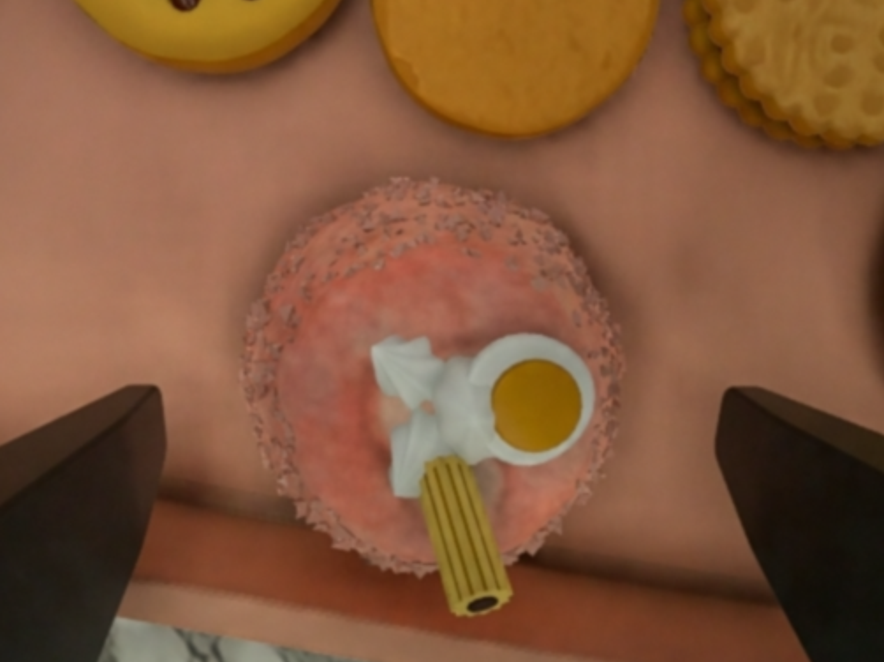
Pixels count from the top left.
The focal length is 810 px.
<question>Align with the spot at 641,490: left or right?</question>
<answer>Right</answer>
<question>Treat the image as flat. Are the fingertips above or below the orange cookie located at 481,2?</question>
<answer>Below</answer>
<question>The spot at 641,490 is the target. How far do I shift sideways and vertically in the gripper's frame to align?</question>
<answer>3.5 centimeters right, 2.2 centimeters down</answer>
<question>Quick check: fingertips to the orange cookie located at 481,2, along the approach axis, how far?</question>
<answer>2.9 centimeters</answer>
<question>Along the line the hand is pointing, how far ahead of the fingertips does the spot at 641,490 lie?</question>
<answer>1.7 centimeters</answer>
